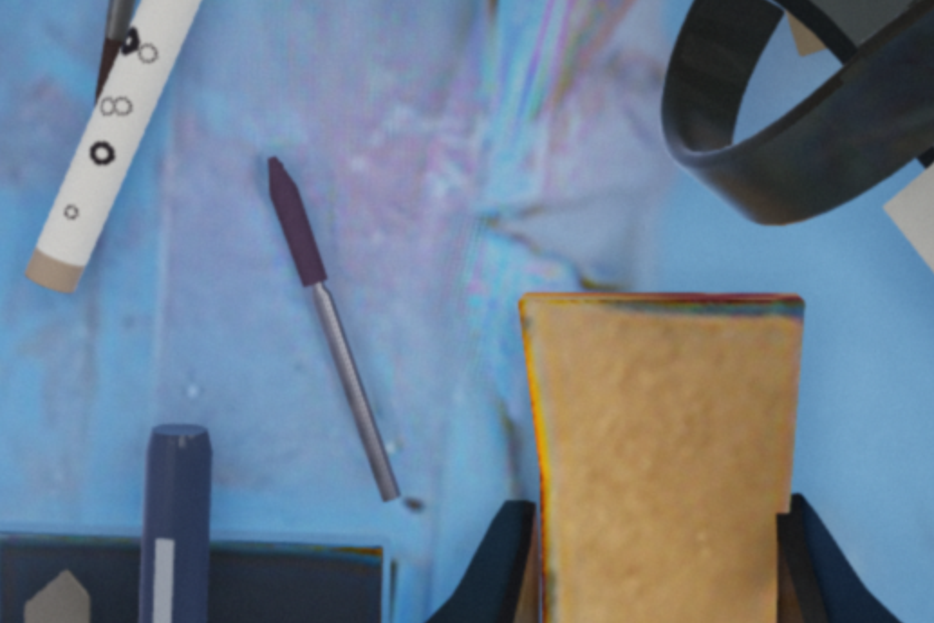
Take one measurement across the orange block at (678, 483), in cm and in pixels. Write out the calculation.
Physical span: about 3.5 cm
Edges: (540, 483), (790, 483)
Span in pixels = 790 - 540 = 250 px
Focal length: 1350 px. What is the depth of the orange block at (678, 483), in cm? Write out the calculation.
Depth = focal length * physical span / span in pixels = 1350 * 3.5 / 250 = 18.9 cm
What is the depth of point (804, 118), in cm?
13.0
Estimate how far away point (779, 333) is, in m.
0.188
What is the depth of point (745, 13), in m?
0.180
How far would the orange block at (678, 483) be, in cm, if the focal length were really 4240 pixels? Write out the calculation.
Depth = focal length * physical span / span in pixels = 4240 * 3.5 / 250 = 59.4 cm
